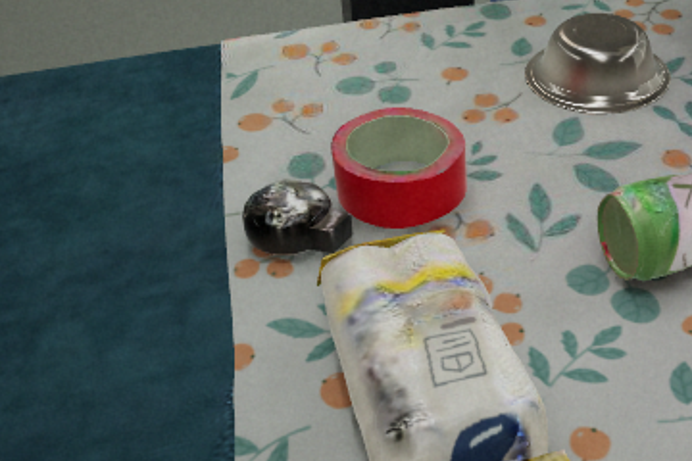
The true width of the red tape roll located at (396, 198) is ten centimetres.
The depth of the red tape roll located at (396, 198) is seventy-seven centimetres.
